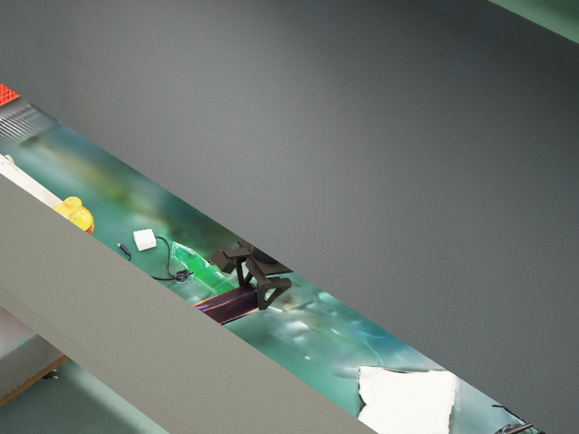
Q: Depth to the white block near (x=148, y=238), please.
A: 3.29 metres
Q: Figure out the depth difference between pixel (x=405, y=390) and the closer pixel (x=451, y=312)
A: 0.64 metres
Q: If you measured straight from the white block near (x=148, y=238) to pixel (x=451, y=312) with a ruler, what would you get?
A: 1.07 metres
